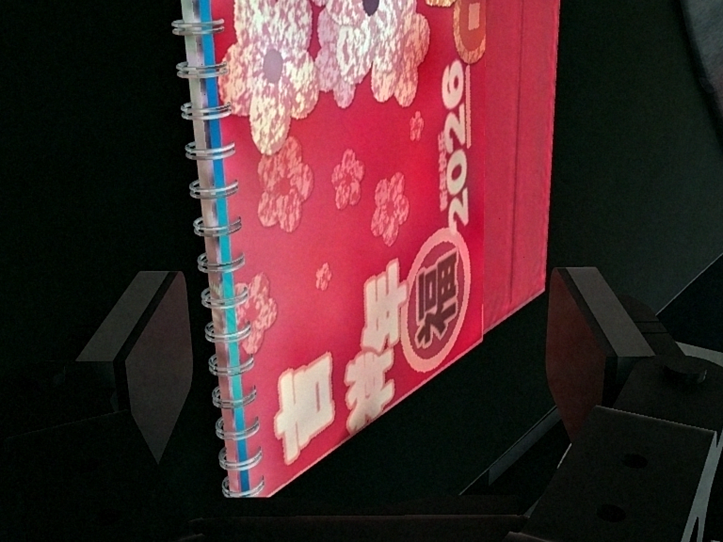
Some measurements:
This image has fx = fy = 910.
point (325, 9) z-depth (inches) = 10.1
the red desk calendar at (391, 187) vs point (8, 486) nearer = point (8, 486)
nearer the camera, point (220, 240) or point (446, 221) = point (220, 240)
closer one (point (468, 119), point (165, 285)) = point (165, 285)
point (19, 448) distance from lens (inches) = 3.5
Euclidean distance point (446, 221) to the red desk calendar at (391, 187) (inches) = 1.6
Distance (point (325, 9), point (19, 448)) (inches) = 7.6
